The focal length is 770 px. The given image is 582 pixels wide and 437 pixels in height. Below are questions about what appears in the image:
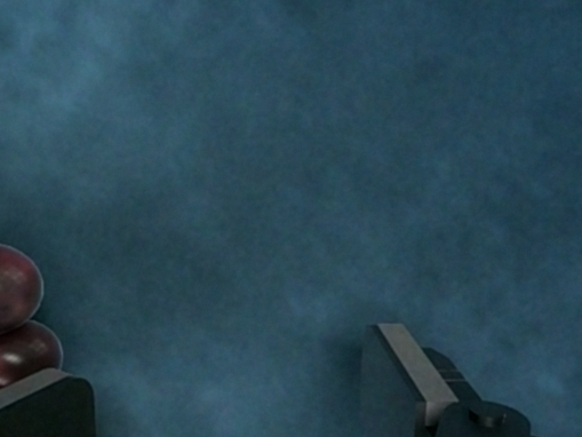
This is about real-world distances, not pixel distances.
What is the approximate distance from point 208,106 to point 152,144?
1.3 cm

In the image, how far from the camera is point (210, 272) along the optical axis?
6.32 inches

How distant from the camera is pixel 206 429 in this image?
0.553ft

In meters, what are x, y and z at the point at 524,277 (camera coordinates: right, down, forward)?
(0.049, 0.013, 0.169)

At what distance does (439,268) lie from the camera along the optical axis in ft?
0.55

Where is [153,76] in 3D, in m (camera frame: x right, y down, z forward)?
(-0.027, -0.028, 0.150)

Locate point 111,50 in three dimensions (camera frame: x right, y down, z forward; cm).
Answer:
(-3.5, -3.2, 14.8)

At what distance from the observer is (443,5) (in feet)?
0.51

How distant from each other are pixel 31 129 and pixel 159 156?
0.03 m

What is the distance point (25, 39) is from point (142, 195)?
0.04 m

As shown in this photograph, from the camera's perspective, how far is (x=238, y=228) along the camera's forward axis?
15.9cm

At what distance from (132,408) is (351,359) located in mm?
49

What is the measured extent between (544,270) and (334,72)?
62mm

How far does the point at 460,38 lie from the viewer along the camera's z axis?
0.16 meters

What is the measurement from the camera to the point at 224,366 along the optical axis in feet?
0.54

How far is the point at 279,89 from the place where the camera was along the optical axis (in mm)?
154

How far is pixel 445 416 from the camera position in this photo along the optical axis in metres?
0.11
